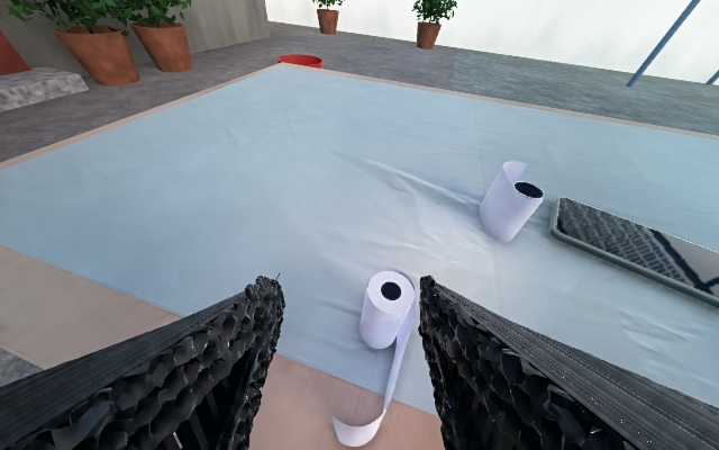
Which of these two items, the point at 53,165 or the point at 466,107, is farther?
the point at 466,107

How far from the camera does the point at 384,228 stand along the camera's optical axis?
244 mm

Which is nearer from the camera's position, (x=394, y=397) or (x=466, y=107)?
(x=394, y=397)

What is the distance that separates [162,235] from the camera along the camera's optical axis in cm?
21.7

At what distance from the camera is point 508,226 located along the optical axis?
0.229 meters

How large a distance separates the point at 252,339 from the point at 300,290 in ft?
0.433

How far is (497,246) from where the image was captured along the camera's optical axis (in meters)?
0.238

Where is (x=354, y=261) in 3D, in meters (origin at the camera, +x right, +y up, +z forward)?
(-0.005, -0.033, 0.213)

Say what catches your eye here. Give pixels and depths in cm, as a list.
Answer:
- black phone (670, 269): 21.9 cm
- white paper roll (383, 321): 13.2 cm

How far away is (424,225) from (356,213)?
0.240ft

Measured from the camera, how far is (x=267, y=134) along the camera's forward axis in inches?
14.55

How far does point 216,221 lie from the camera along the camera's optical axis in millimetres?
235

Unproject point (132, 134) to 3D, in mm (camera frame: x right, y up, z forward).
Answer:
(-325, 129, 339)

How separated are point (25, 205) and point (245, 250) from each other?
8.97 inches

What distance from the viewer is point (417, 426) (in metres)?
0.136

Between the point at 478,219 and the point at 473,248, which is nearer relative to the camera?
the point at 473,248

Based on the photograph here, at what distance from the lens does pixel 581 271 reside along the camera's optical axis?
224mm

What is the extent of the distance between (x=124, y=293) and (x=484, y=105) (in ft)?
2.219
